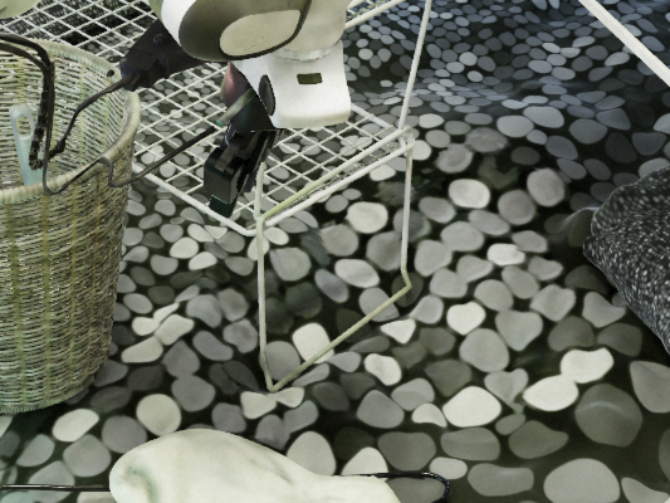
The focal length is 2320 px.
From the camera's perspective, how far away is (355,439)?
2219 millimetres

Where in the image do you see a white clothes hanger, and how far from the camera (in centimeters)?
[605, 15], 188.4 centimeters

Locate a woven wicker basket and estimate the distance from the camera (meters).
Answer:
(86,331), 2.197 meters

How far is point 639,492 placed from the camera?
85.60 inches

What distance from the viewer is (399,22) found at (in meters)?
2.78

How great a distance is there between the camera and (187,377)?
2.26 m

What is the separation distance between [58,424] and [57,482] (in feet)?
0.27

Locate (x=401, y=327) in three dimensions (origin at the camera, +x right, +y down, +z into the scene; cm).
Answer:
(6.8, 7.8, 238.7)

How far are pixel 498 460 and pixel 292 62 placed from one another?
0.54m

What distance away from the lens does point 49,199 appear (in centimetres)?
205.1

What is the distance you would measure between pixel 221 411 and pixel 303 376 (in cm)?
12.2

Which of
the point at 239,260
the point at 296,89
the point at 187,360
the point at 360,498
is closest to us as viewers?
the point at 296,89

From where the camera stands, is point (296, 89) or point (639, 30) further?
point (639, 30)

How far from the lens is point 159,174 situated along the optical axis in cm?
253.6

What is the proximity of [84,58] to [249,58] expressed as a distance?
1.523ft

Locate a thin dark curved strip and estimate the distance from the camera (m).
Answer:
(48, 487), 2.118 m

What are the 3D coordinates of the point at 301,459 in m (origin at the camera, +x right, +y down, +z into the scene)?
(-0.032, 0.197, 2.200)

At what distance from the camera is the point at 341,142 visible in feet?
8.56

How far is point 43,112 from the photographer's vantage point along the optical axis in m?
1.68

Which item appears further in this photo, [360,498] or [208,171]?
[360,498]

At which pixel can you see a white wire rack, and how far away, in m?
(260,229), 2.212 m
